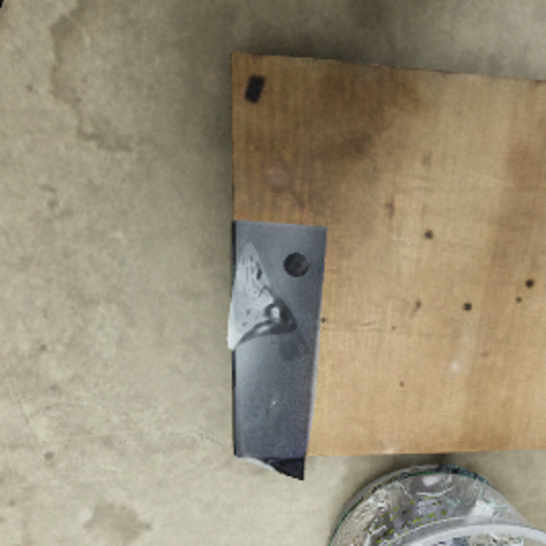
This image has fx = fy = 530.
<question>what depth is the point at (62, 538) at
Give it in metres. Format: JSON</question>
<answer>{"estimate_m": 0.227}</answer>
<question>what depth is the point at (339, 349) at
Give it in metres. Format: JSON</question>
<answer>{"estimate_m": 0.195}</answer>
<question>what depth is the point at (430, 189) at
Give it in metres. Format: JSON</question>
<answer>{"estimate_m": 0.186}</answer>
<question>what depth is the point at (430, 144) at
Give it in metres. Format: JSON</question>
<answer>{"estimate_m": 0.184}</answer>
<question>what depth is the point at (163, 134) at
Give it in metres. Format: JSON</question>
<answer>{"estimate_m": 0.206}</answer>
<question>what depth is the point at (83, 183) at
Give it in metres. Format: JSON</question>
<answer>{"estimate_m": 0.209}</answer>
